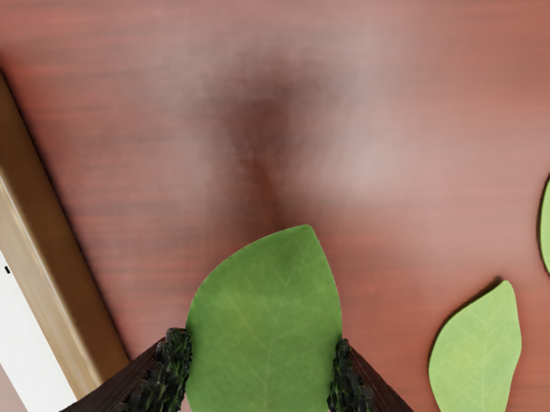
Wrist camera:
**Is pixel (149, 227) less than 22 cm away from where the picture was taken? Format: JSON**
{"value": true}

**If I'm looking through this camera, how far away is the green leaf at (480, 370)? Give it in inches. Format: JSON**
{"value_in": 6.4}

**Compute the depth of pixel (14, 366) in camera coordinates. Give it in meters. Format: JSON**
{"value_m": 0.139}

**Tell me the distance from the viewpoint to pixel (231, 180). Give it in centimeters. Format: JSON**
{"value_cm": 13.8}

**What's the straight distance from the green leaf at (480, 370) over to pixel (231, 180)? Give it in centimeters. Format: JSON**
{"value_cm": 15.3}

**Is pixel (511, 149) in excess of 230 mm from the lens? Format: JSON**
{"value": false}

